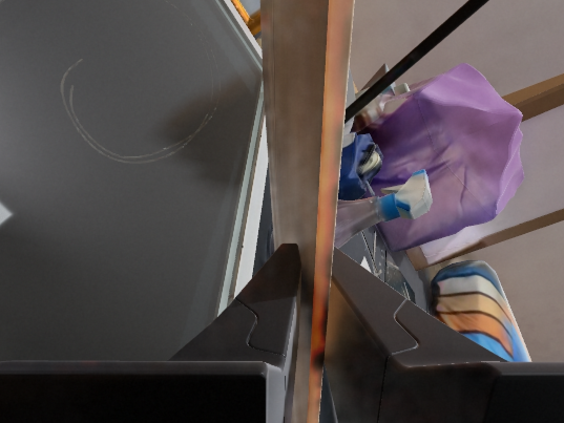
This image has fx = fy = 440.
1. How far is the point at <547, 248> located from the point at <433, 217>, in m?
My estimate is 0.980 m.
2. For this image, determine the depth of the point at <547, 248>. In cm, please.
The camera is 172.2 cm from the point at <547, 248>.
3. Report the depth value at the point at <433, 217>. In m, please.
I'd say 1.017 m.
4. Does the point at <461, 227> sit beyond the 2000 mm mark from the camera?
no
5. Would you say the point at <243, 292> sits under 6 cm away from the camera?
no
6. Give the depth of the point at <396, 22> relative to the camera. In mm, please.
1287 mm or so.
